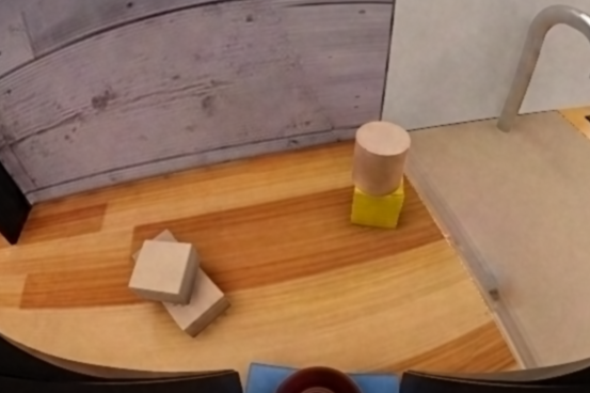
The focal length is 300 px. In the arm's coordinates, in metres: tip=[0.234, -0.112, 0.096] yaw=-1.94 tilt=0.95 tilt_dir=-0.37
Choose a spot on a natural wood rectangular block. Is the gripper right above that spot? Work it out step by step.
Natural wood rectangular block: at (190, 321)
Going straight down, the gripper lands at: (321, 390)
Gap right in the picture ≈ -0.062 m
Gap up in the picture ≈ 0.027 m
Picture right, in the arm's axes = (cos(yaw), sin(yaw)) = (cos(-1.94), sin(-1.94)) = (-0.361, -0.933)
Picture up, in the arm's axes = (-sin(yaw), cos(yaw)) = (0.933, -0.361)
Move = gap right × picture right + gap up × picture up = -0.062 × (-0.361, -0.933) + 0.027 × (0.933, -0.361) = (0.048, 0.048) m
New position = tip + move = (0.234, -0.112) + (0.048, 0.048) = (0.282, -0.064) m
Distance to move = √(0.048² + 0.048²) = 0.068 m
Lined up (within 0.02 m)? 0.068 ≥ 0.02, so no
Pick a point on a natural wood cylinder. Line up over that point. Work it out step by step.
Natural wood cylinder: at (373, 140)
Going straight down, the gripper lands at: (321, 390)
Gap right in the picture ≈ 0.025 m
Gap up in the picture ≈ 0.106 m
Picture right, in the arm's axes = (cos(yaw), sin(yaw)) = (cos(-1.94), sin(-1.94)) = (-0.361, -0.933)
Picture up, in the arm's axes = (-sin(yaw), cos(yaw)) = (0.933, -0.361)
Move = gap right × picture right + gap up × picture up = 0.025 × (-0.361, -0.933) + 0.106 × (0.933, -0.361) = (0.090, -0.062) m
New position = tip + move = (0.234, -0.112) + (0.090, -0.062) = (0.324, -0.174) m
Distance to move = √(0.090² + (-0.062)²) = 0.109 m
Lined up already (within 0.02 m)? 0.109 ≥ 0.02, so no
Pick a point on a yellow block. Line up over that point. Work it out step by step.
Yellow block: at (368, 209)
Going straight down, the gripper lands at: (321, 390)
Gap right in the picture ≈ 0.026 m
Gap up in the picture ≈ 0.097 m
Picture right, in the arm's axes = (cos(yaw), sin(yaw)) = (cos(-1.94), sin(-1.94)) = (-0.361, -0.933)
Picture up, in the arm's axes = (-sin(yaw), cos(yaw)) = (0.933, -0.361)
Move = gap right × picture right + gap up × picture up = 0.026 × (-0.361, -0.933) + 0.097 × (0.933, -0.361) = (0.081, -0.059) m
New position = tip + move = (0.234, -0.112) + (0.081, -0.059) = (0.315, -0.171) m
Distance to move = √(0.081² + (-0.059)²) = 0.100 m
Lined up already (within 0.02 m)? 0.100 ≥ 0.02, so no
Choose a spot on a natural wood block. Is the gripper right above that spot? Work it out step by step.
Natural wood block: at (164, 274)
Going straight down, the gripper lands at: (321, 390)
Gap right in the picture ≈ -0.074 m
Gap up in the picture ≈ 0.045 m
Picture right, in the arm's axes = (cos(yaw), sin(yaw)) = (cos(-1.94), sin(-1.94)) = (-0.361, -0.933)
Picture up, in the arm's axes = (-sin(yaw), cos(yaw)) = (0.933, -0.361)
Move = gap right × picture right + gap up × picture up = -0.074 × (-0.361, -0.933) + 0.045 × (0.933, -0.361) = (0.069, 0.053) m
New position = tip + move = (0.234, -0.112) + (0.069, 0.053) = (0.303, -0.059) m
Distance to move = √(0.069² + 0.053²) = 0.087 m
Lined up (within 0.02 m)? 0.087 ≥ 0.02, so no
